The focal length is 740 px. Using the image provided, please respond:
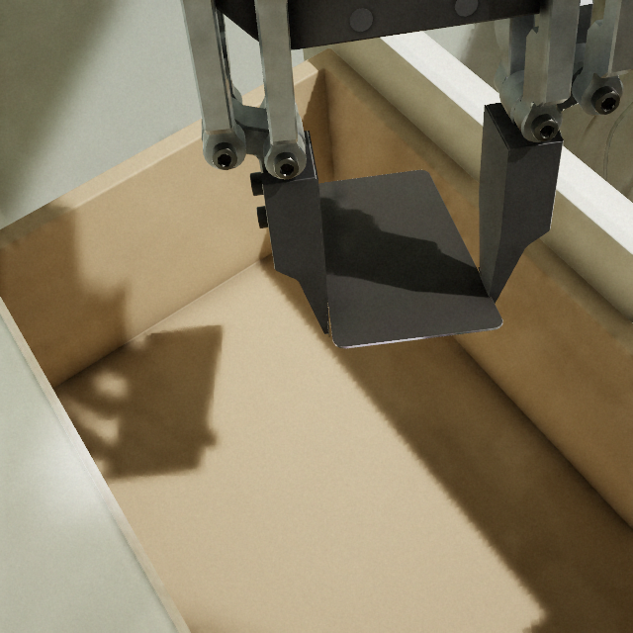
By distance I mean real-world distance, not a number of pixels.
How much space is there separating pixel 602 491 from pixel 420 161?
6.64 inches

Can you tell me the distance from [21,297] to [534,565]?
0.25 metres

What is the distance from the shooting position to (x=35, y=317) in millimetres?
338

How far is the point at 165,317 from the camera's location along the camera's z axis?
40.0 cm

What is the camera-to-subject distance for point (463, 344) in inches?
14.81

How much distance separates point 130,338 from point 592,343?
235mm

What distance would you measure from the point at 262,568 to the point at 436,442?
0.328 ft

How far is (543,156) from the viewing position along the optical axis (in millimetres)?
168

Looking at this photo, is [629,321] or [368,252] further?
[629,321]

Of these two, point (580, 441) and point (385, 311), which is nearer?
point (385, 311)

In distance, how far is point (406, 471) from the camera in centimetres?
35.0

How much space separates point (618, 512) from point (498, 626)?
75mm

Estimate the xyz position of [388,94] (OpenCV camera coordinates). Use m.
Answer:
(0.031, -0.096, 0.319)

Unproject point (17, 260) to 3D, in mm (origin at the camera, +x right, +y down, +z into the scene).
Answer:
(-124, -23, 307)

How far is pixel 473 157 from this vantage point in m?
0.29

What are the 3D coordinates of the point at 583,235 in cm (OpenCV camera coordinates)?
(9.3, -2.8, 25.7)

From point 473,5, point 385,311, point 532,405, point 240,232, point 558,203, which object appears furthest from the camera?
point 240,232

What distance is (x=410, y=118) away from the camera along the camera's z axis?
0.31m

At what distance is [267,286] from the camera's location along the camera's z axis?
1.332 feet

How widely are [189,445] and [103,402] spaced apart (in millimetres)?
53

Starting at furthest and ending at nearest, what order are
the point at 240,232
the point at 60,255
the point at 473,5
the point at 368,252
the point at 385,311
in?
1. the point at 240,232
2. the point at 60,255
3. the point at 368,252
4. the point at 385,311
5. the point at 473,5

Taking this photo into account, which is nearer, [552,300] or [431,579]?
[552,300]

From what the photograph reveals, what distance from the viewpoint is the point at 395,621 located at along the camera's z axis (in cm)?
31.8
